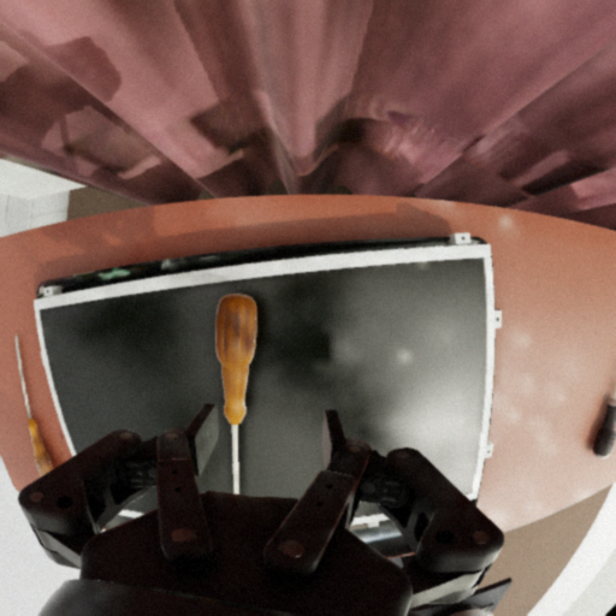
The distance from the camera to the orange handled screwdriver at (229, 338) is 20.2 cm.
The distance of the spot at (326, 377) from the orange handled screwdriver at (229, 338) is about 8.2 cm.
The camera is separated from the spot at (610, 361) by 27.4 cm.
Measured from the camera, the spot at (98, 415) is 24.1 cm away.
